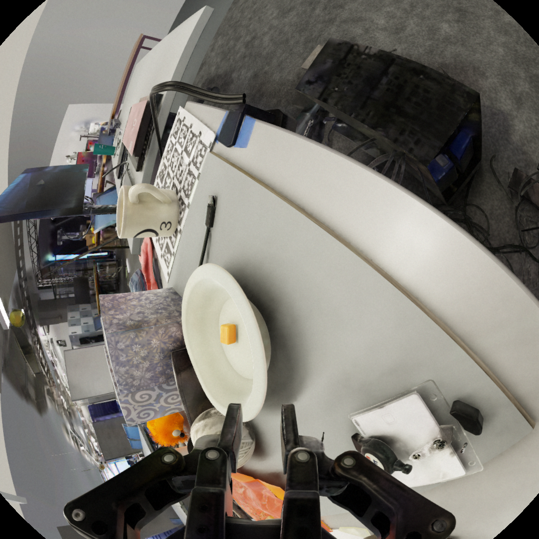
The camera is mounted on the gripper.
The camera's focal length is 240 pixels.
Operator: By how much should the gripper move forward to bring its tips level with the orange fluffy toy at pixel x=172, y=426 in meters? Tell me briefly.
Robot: 0.239 m or so.
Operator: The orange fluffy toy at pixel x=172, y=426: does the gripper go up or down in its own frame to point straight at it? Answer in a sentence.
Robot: The gripper should go down.
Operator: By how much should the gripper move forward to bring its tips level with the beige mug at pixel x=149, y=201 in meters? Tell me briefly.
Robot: 0.219 m or so.
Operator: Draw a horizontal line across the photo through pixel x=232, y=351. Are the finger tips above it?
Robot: No.
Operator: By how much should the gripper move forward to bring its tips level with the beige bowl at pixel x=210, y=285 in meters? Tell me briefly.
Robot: 0.120 m or so.
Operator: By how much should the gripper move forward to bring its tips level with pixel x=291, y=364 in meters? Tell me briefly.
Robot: 0.072 m or so.
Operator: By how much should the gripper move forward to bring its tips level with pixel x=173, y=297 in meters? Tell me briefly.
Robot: 0.232 m or so.
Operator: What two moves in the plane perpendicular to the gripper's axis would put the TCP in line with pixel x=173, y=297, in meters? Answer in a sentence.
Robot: You'd move 0.143 m left and 0.020 m up.
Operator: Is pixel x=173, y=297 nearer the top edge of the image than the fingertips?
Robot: Yes.
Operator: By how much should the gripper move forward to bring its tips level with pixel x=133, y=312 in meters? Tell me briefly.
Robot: 0.166 m or so.
